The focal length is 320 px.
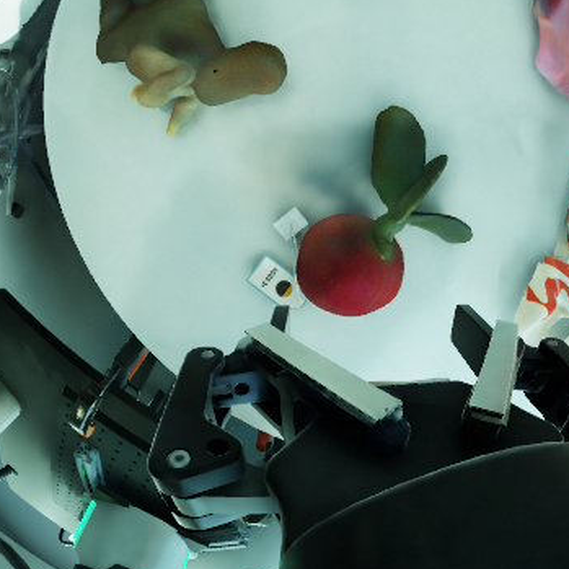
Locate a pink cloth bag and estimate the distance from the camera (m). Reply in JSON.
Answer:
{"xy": [568, 49], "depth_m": 0.142}

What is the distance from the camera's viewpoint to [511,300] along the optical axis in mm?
274

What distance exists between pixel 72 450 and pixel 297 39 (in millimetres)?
551

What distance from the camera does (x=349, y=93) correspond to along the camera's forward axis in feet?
0.74

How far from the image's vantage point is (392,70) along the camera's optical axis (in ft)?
0.71

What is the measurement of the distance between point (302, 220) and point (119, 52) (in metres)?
0.22

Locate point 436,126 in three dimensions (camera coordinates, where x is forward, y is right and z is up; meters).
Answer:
(0.228, 0.127, 0.134)

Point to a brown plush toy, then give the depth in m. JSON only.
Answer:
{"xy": [165, 35], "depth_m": 0.171}

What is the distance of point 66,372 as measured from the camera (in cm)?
30.0

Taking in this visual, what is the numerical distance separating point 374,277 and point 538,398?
13.1cm

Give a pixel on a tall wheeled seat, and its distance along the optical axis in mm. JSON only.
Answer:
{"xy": [23, 137], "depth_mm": 845}

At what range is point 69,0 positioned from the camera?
0.648 feet

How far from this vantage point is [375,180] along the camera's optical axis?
0.24 meters

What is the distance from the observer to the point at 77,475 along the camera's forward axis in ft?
1.22

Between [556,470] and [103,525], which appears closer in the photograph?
[556,470]

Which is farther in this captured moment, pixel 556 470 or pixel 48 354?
pixel 48 354

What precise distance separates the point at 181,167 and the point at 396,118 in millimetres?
183

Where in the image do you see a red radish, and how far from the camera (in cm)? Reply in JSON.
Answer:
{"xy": [359, 269], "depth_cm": 20.7}

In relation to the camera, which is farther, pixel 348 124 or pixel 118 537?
pixel 118 537

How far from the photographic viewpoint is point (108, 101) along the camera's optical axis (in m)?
0.24

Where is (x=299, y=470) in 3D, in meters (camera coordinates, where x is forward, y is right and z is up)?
(0.066, 0.003, -0.043)
